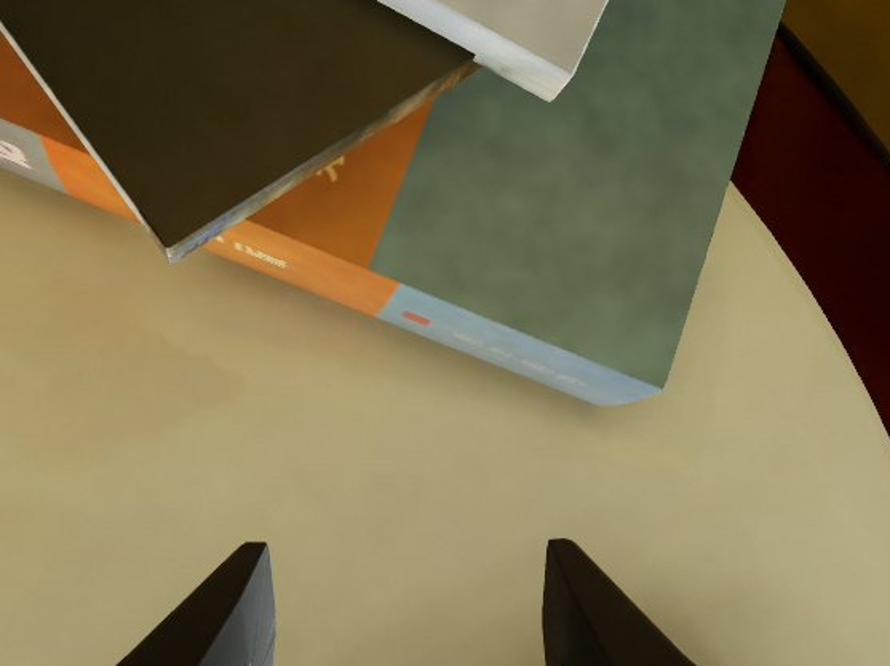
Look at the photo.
The point at [203, 134] is the target. How far do I shift sideways and vertically to align (cm)? Answer: Move the gripper 2.7 cm left and 4.7 cm up.
What vertical correction in the tool frame aligns the tool tip with the point at [611, 37] (cm)? Answer: Estimate: 4.5 cm up.
How far to go forward till I'm level with the point at [203, 134] (cm)? Answer: It's 3.4 cm.
How far from the tips of my gripper is the point at [481, 358] (cm)? Answer: I estimate 10.4 cm.
what's the side-to-side gap from the fingers to the point at [611, 37]
Measure in cm. Answer: 4.2 cm right, roughly.
Estimate how much forward motion is left before the fingertips draw level with the point at [611, 37]. Measure in cm. Answer: Close to 11.4 cm.
